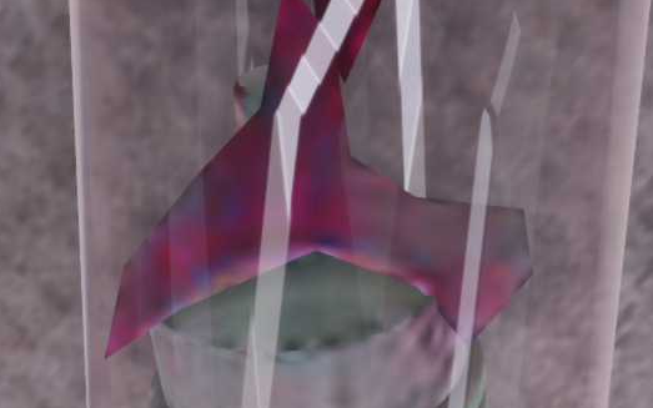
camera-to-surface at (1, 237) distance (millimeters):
181
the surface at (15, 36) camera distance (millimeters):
171
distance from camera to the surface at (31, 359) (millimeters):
188
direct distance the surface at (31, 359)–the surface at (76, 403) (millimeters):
9
